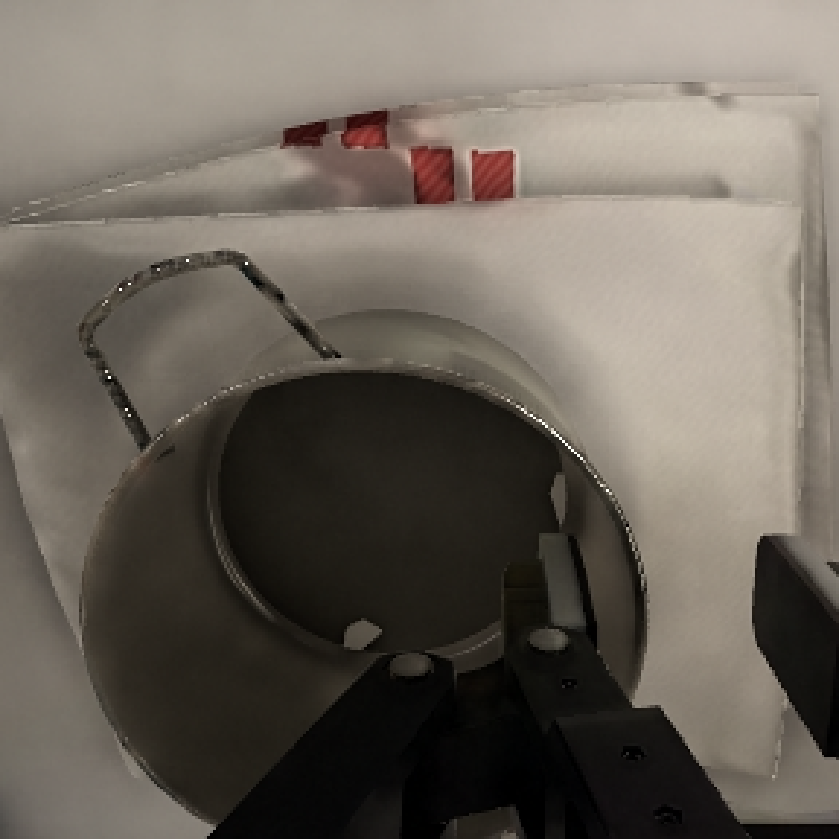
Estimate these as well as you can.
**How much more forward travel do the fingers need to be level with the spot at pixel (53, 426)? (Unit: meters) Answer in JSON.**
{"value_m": 0.036}

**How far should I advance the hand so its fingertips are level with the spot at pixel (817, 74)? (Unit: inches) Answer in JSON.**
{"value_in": 2.3}

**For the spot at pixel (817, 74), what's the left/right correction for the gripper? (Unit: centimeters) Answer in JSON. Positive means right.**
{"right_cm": 4.0}

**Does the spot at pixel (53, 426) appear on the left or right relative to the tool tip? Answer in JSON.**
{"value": "left"}

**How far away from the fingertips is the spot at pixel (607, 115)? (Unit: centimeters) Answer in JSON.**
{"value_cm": 9.9}

